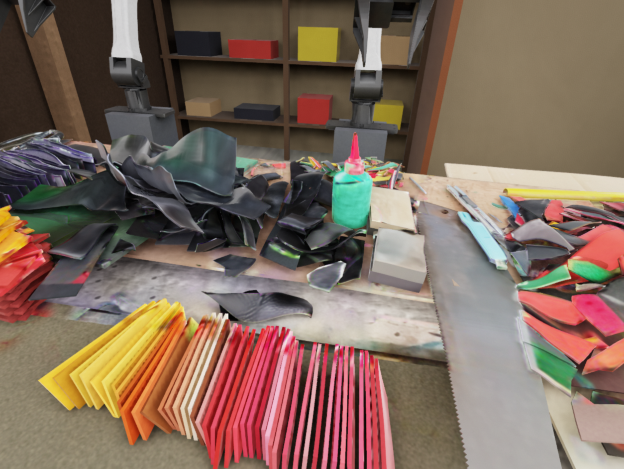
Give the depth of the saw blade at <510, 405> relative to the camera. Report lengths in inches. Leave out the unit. 9.9
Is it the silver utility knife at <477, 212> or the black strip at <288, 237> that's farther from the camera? silver utility knife
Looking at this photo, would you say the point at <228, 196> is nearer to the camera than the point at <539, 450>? No
